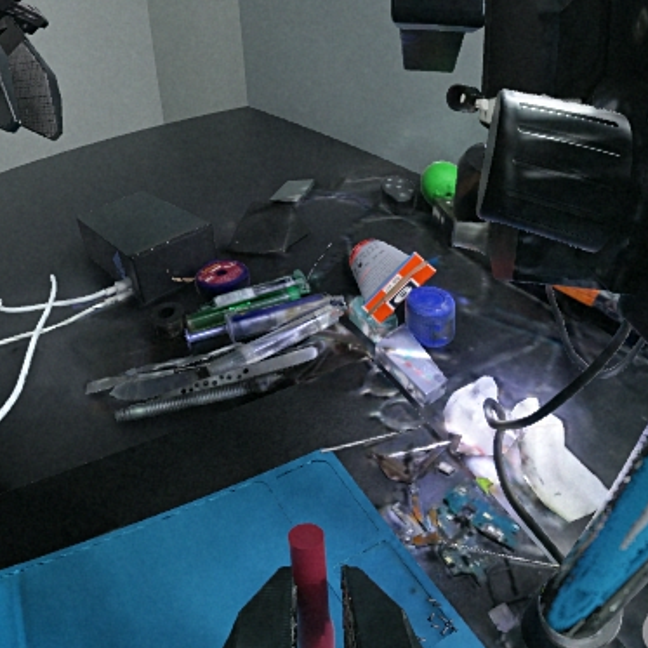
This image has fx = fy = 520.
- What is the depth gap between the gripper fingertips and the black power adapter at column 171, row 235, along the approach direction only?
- Along the tool axis, the black power adapter at column 171, row 235 sits beyond the tool tip by 39.2 centimeters.
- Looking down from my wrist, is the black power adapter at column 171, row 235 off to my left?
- yep
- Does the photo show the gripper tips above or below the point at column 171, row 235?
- The gripper tips appear below the point at column 171, row 235 in the photo.
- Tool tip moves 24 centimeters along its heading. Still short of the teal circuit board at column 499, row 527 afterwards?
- nope
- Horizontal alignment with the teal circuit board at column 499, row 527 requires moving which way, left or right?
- The side of the gripper that the teal circuit board at column 499, row 527 is on is the right.
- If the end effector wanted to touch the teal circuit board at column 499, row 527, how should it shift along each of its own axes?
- Using the gripper's own axes, the move from the fingertips to the teal circuit board at column 499, row 527 is 9.9 centimeters right, 10.6 centimeters down and 12.2 centimeters forward.
